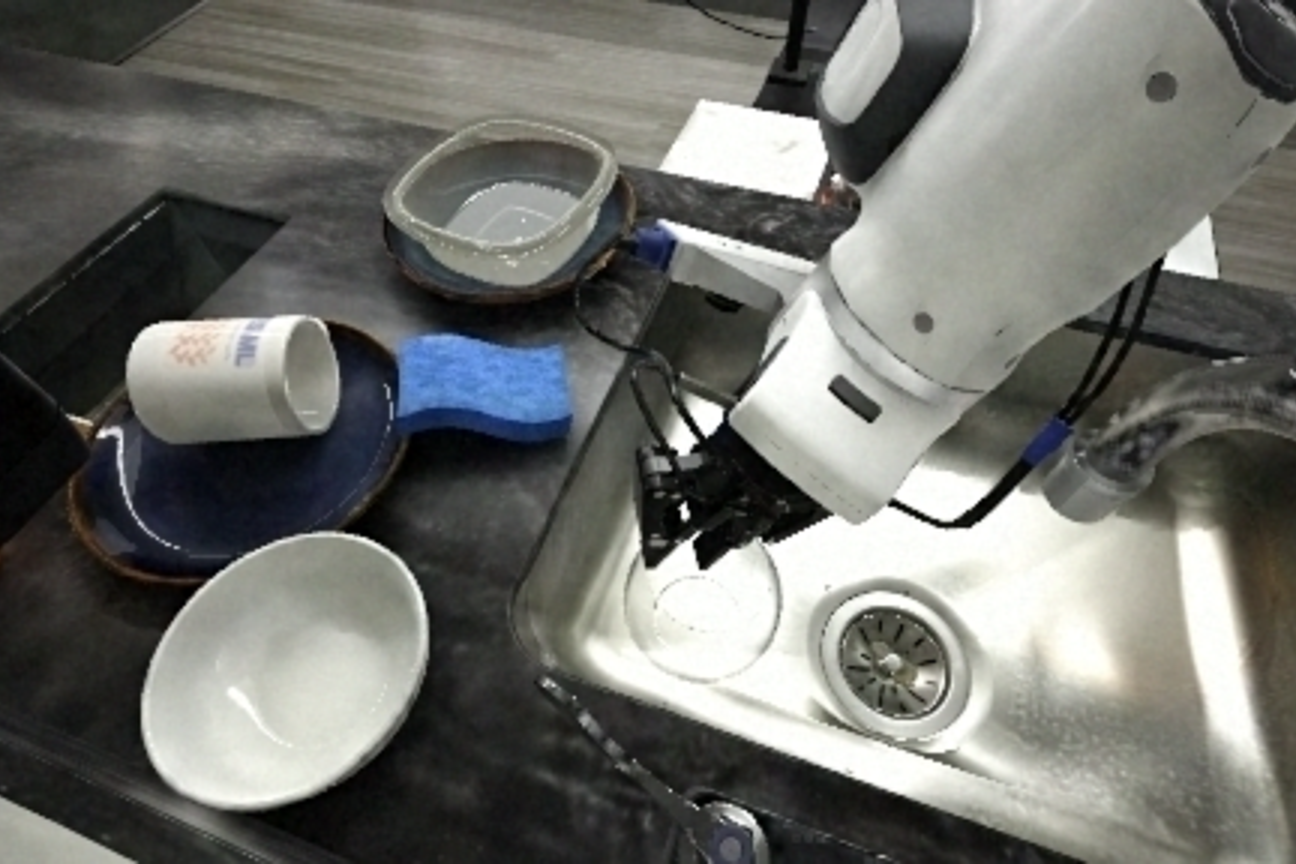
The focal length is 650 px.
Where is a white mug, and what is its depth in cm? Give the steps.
Position in the image: (169, 367)
Opposite edges: (229, 321), (235, 440)
Size in the image = √((235 − 229)² + (440 − 321)²) = 119 px
Real size ≈ 7.7 cm
Depth = focal length × real size ÷ size in the image = 650 × 7.7 ÷ 119 = 42.1 cm
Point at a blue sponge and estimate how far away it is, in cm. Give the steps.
Position in the image: (490, 400)
Opposite edges: (399, 383), (569, 395)
Size in the image = √((569 − 399)² + (395 − 383)²) = 170 px
Real size ≈ 11.4 cm
Depth = focal length × real size ÷ size in the image = 650 × 11.4 ÷ 170 = 43.6 cm
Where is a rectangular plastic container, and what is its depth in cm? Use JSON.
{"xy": [517, 142], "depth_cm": 60.8}
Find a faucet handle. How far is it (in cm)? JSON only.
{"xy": [700, 829], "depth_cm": 27.7}
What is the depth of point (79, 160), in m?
0.679
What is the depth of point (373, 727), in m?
0.348
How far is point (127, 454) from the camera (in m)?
0.454
